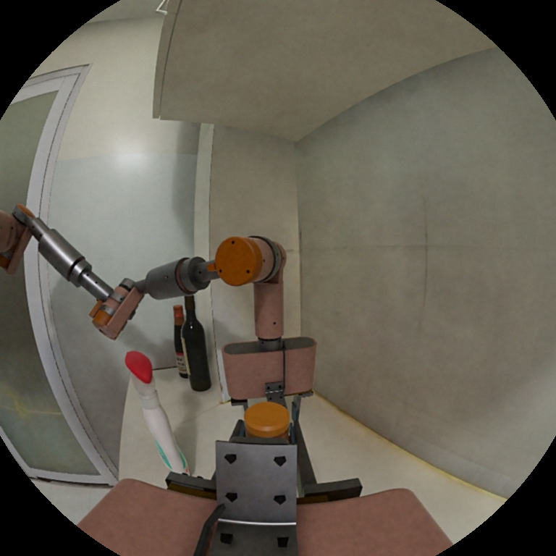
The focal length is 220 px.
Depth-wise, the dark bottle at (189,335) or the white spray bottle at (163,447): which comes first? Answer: the white spray bottle
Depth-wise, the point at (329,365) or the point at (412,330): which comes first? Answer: the point at (412,330)
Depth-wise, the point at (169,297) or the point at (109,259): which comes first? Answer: the point at (169,297)
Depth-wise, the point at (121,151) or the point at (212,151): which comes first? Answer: the point at (212,151)
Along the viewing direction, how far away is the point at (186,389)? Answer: approximately 0.595 m
